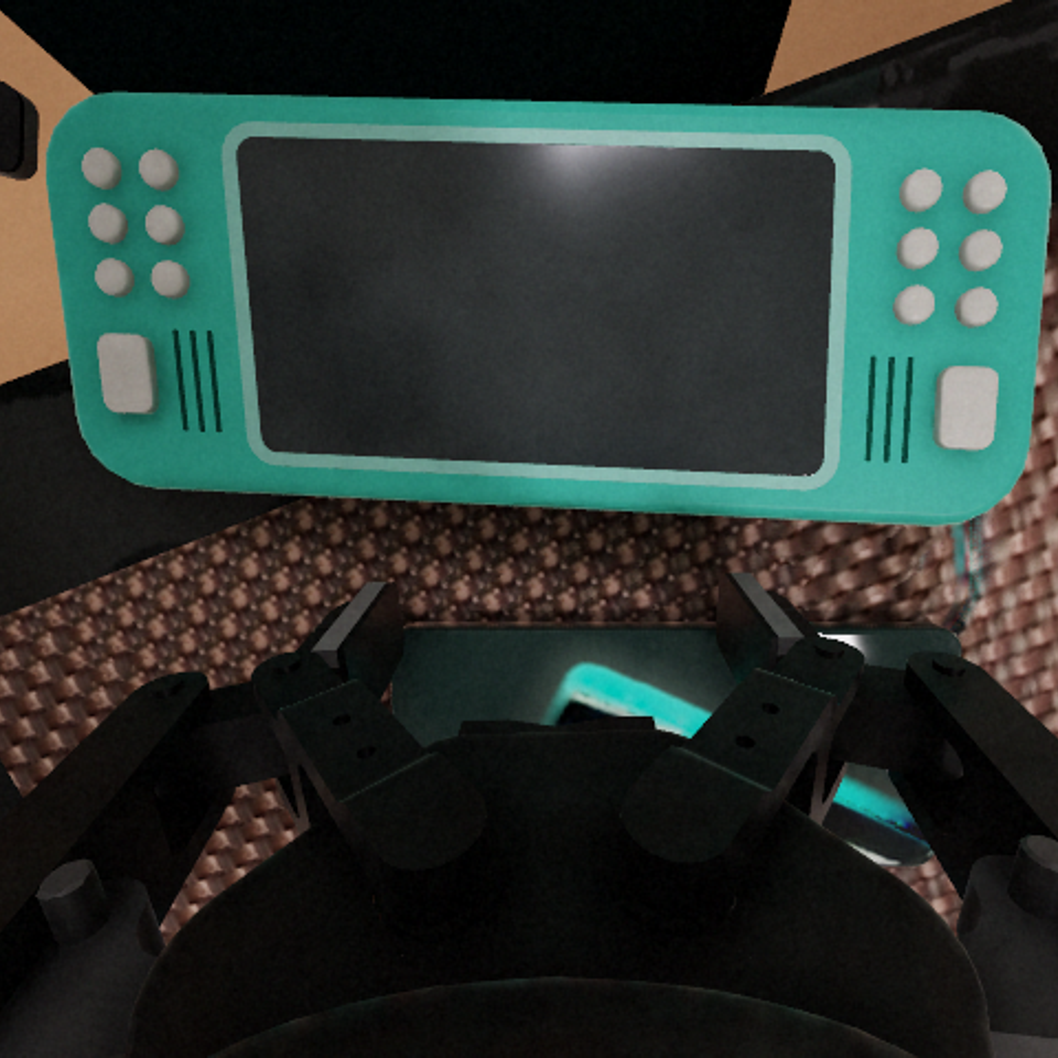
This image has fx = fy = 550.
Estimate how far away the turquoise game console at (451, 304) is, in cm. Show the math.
True size ~ 21.8 cm
Edges: (61, 295), (1040, 320)
Apparent size = sqrt((1040 - 61)**2 + (320 - 295)**2) = 979 px
Distance from the camera = focal length * true size / apparent size = 550 * 21.8 / 979 = 12.2 cm
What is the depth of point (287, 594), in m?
0.16
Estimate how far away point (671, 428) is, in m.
0.12
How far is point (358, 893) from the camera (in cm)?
6.0
